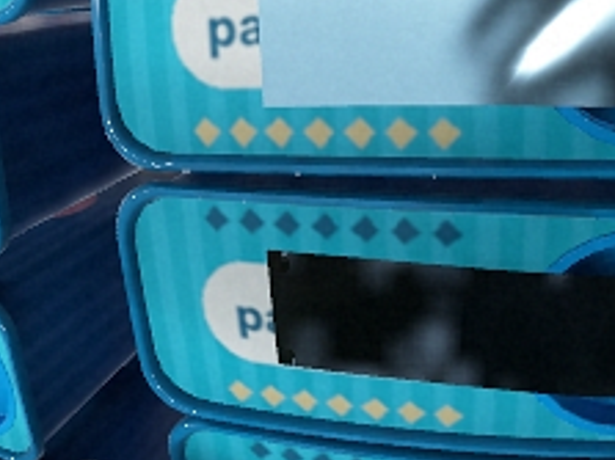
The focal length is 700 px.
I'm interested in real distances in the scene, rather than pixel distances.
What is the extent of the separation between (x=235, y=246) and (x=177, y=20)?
0.03 m

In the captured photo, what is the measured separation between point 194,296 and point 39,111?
4.1 cm

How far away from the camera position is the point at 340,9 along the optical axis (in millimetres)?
72

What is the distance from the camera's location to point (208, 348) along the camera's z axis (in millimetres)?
94

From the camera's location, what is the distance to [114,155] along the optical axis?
0.415 feet

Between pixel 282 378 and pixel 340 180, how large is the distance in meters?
0.03

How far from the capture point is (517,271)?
2.93 inches

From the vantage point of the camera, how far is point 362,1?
0.232 ft

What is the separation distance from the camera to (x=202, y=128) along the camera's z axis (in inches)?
3.25

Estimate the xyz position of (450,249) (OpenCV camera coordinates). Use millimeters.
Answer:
(16, 2, 77)

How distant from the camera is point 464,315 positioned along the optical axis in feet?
0.26

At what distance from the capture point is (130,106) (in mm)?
85

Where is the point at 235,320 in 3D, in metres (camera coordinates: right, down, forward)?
(-0.009, 0.012, 0.090)

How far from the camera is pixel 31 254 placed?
12.4 cm

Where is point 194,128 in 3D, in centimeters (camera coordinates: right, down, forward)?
(-1.4, -1.2, 8.3)
